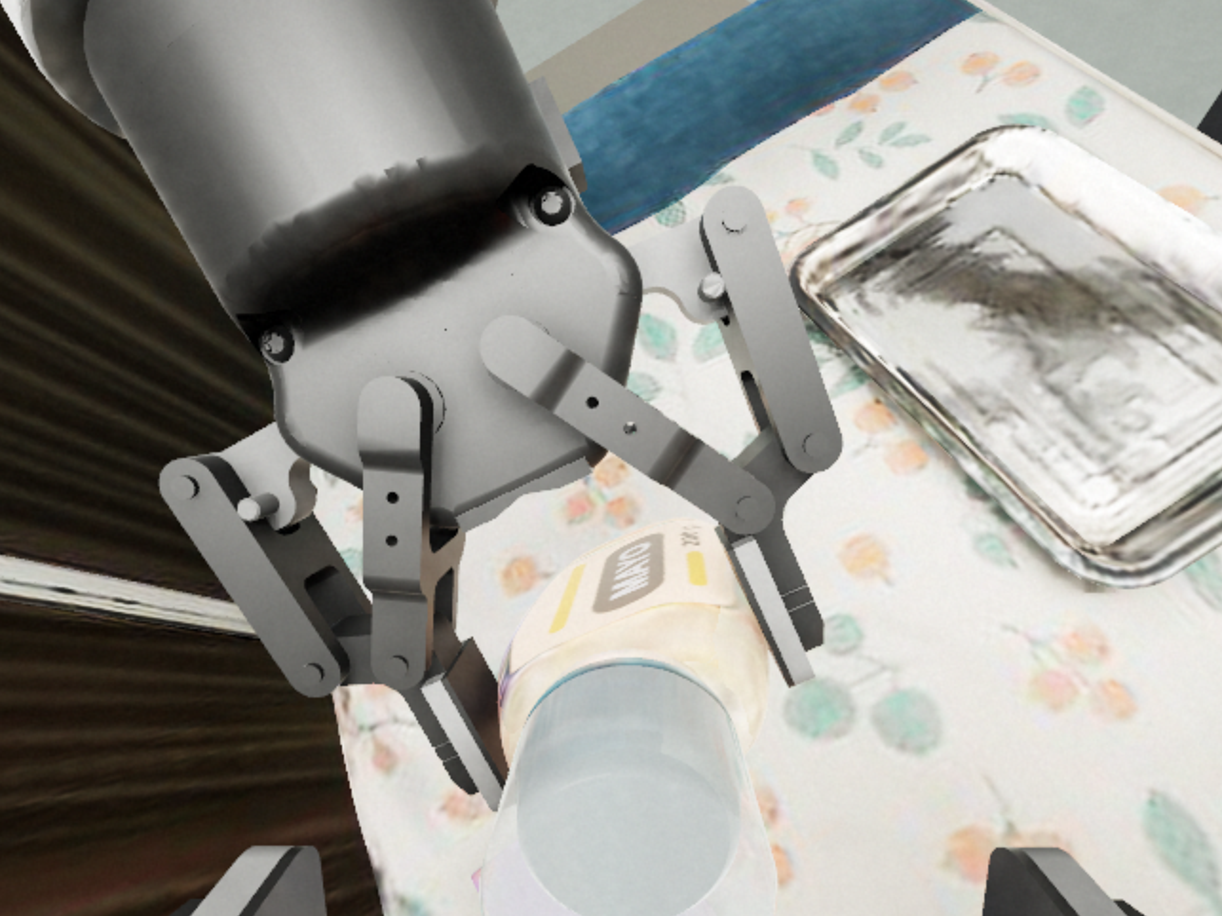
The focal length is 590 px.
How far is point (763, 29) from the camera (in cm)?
48.0
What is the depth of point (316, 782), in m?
0.640
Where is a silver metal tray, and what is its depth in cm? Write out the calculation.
Pixel: (1002, 291)
Opposite edges: (971, 476), (1214, 228)
Span in pixels = sqrt((1214 - 971)**2 + (476 - 228)**2) = 347 px
True span ~ 18.9 cm
Distance from the camera = focal length * true span / span in pixels = 590 * 18.9 / 347 = 32.1 cm
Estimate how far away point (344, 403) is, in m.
0.121
